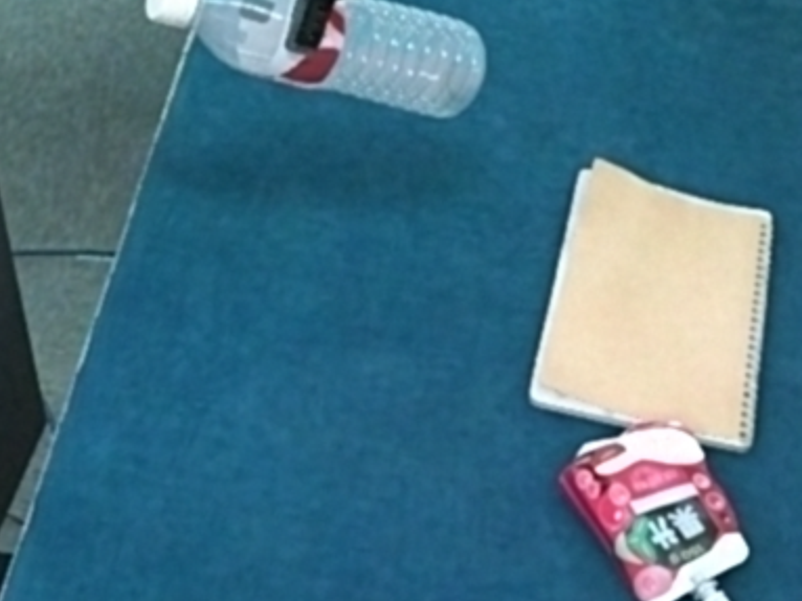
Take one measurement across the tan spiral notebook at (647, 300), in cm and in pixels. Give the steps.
Physical size ≈ 15.1 cm
Opposite edges: (555, 280), (763, 327)
Size in the image = √((763 - 555)² + (327 - 280)²) = 213 px
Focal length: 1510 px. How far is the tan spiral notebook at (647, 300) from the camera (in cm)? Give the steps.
Depth = focal length × physical size / size in the image = 1510 × 15.1 / 213 = 107.0 cm
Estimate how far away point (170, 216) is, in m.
1.110
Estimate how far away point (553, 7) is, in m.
1.301
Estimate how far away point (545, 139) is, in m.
1.193
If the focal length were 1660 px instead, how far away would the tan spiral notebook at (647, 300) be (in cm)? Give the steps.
Depth = focal length × physical size / size in the image = 1660 × 15.1 / 213 = 117.7 cm
